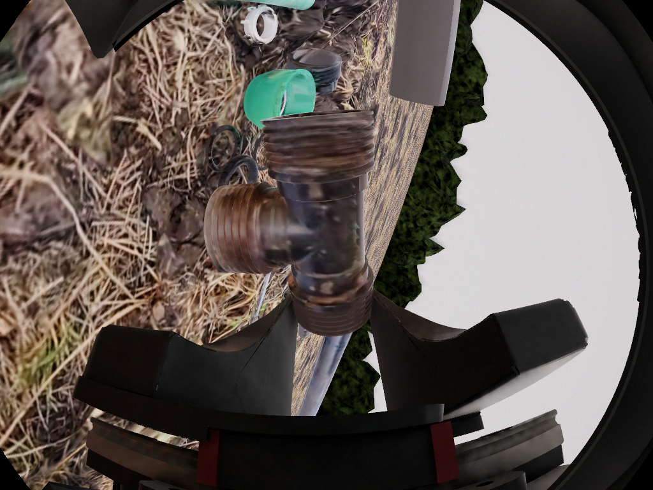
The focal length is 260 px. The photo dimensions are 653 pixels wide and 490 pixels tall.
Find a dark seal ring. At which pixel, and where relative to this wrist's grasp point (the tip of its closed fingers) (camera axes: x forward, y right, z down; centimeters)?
[237, 159], offset (7.6, -8.2, -10.1)

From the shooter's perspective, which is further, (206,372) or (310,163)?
(310,163)

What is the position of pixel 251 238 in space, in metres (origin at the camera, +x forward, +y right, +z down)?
(0.103, -0.030, -0.002)

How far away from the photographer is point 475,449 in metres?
0.025

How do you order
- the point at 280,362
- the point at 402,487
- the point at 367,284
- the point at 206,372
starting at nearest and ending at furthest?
the point at 402,487 → the point at 206,372 → the point at 280,362 → the point at 367,284

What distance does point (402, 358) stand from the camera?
0.265 ft

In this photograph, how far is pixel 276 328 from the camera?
9.8 centimetres

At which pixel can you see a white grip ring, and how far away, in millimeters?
(266,36), 176 millimeters

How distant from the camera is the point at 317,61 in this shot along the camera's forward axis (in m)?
0.248

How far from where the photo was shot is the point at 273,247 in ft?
0.350

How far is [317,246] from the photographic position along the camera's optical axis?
0.106 m

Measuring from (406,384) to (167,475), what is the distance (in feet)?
0.243

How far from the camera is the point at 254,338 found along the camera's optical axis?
0.263ft

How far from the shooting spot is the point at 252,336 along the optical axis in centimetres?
8.2

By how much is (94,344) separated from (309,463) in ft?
0.137

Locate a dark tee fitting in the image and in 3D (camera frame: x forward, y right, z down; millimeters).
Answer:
(308, 219), at (100, -7, -10)

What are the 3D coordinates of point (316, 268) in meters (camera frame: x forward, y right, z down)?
(0.112, -0.004, 0.010)

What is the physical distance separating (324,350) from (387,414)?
0.780ft

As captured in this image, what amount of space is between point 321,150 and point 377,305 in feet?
0.238

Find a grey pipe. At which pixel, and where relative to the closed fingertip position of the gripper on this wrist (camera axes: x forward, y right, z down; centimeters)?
(422, 84), offset (-5.5, 3.6, -8.8)
